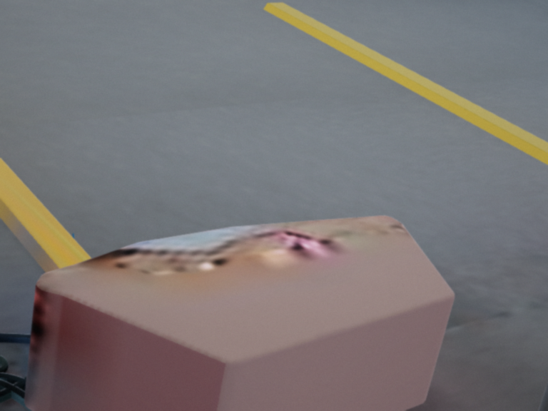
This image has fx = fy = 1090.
[INFO] pixel (340, 340) → pixel (415, 392) length (cm): 12.5
[INFO] distance camera to pixel (415, 392) (cm): 83.6
[INFO] d(pixel (282, 284), pixel (320, 284)) (cm): 2.9
